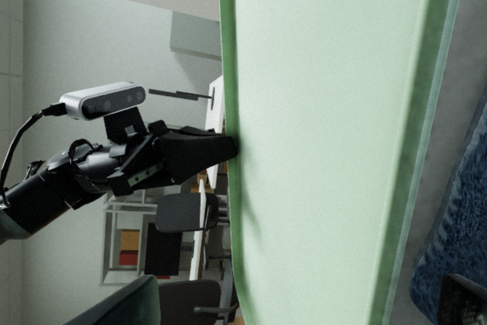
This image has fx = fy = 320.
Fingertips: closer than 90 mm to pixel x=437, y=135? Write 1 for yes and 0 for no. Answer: 0
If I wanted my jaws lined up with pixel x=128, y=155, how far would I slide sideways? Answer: 178 mm to the left
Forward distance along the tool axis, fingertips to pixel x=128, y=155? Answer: 248 mm
